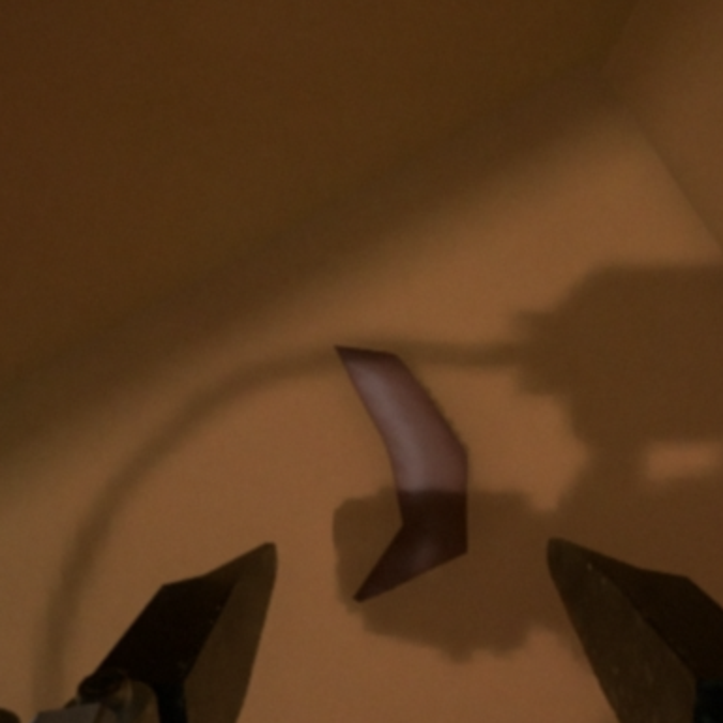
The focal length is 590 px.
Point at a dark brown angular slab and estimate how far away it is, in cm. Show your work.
Location: (427, 466)
Opposite edges: (397, 355), (414, 578)
Span in pixels = √((414 − 397)² + (578 − 355)²) = 224 px
Physical span ≈ 5.8 cm
Distance = focal length × physical span ÷ span in pixels = 590 × 5.8 ÷ 224 = 15.3 cm
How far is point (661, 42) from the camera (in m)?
0.143
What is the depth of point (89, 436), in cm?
16.4
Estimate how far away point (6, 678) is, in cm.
15.8
